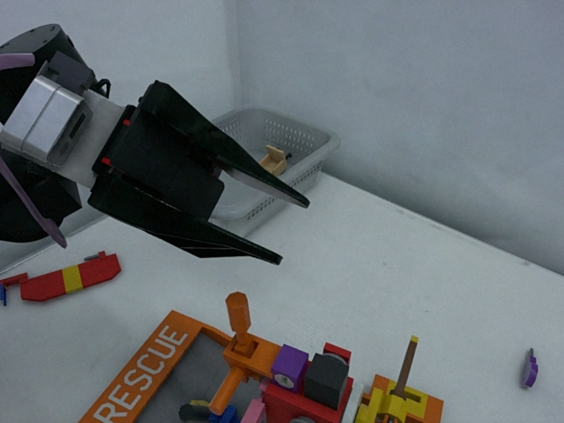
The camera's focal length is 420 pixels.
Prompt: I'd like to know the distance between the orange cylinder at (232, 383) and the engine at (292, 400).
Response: 5 cm

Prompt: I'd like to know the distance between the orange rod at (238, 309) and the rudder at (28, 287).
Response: 49 cm

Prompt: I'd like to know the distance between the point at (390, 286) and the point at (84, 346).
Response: 47 cm

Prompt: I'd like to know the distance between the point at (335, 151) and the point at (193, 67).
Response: 38 cm

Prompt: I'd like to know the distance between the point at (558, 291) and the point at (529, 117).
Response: 28 cm

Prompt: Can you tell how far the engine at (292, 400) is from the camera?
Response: 35 cm

